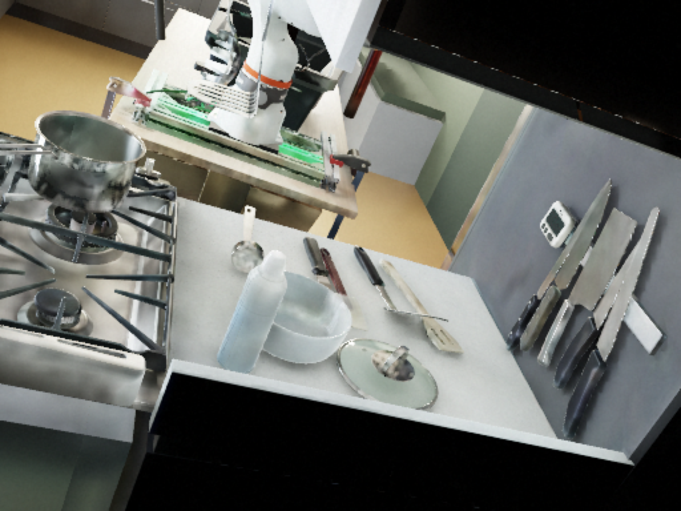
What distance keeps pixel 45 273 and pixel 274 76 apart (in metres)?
0.759

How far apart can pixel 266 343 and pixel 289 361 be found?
0.053 metres

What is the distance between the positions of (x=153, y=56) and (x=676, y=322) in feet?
5.300

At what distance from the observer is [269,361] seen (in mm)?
1173

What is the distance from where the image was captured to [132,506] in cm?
102.5

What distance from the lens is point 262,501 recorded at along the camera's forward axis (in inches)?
41.63

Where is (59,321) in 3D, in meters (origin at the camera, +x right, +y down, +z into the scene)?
(-0.361, 0.085, 0.997)

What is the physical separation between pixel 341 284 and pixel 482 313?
1.078 feet

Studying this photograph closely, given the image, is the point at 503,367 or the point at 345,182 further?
the point at 345,182

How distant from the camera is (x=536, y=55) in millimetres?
786

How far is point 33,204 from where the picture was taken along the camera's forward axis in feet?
4.449

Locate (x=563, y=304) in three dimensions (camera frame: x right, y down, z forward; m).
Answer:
(0.386, 0.084, 1.346)

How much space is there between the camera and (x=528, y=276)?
1512 millimetres

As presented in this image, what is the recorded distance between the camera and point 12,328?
0.941 metres

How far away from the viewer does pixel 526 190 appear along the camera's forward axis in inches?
63.27

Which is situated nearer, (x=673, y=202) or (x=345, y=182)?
(x=673, y=202)

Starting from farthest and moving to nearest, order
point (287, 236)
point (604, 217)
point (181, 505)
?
point (287, 236) → point (604, 217) → point (181, 505)
